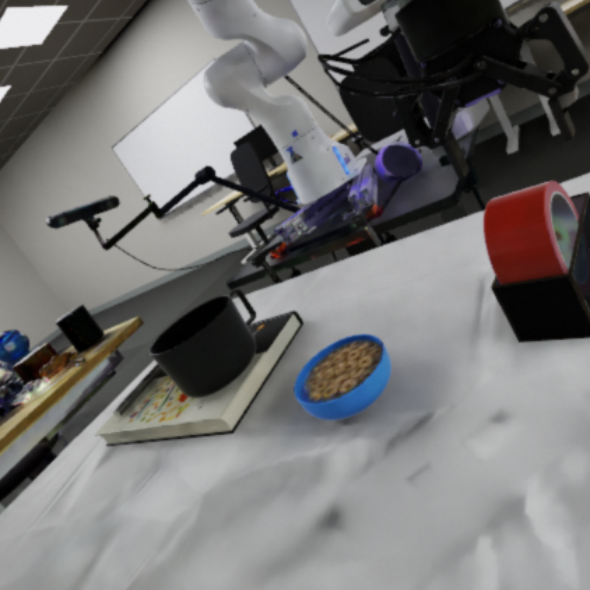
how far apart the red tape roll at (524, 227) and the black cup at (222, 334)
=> 0.351 meters
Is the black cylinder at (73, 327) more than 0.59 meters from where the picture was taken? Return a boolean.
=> true
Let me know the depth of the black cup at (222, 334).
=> 0.546 meters
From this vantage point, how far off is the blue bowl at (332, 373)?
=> 0.445 meters
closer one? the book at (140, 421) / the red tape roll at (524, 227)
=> the red tape roll
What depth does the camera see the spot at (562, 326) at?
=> 0.360 meters
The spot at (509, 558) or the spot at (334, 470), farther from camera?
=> the spot at (334, 470)
